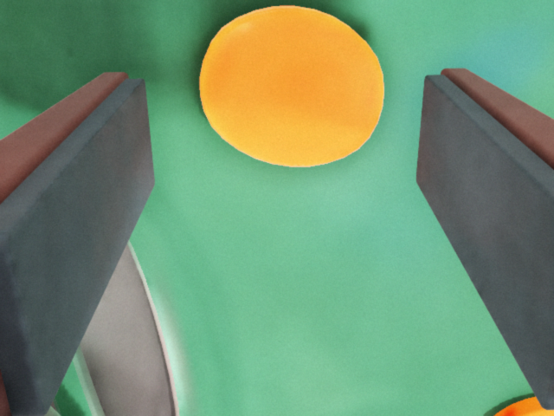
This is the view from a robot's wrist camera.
depth of the carrot slice at 260,79
Use cm.
12.9 centimetres
From this vantage point, how far off is the surface at 279,405? Use cm.
17.1 centimetres
Depth to the surface at 346,205, please. Use cm.
14.7 centimetres
Is the surface at 280,40 or the surface at 280,229 the nearer one?
the surface at 280,40
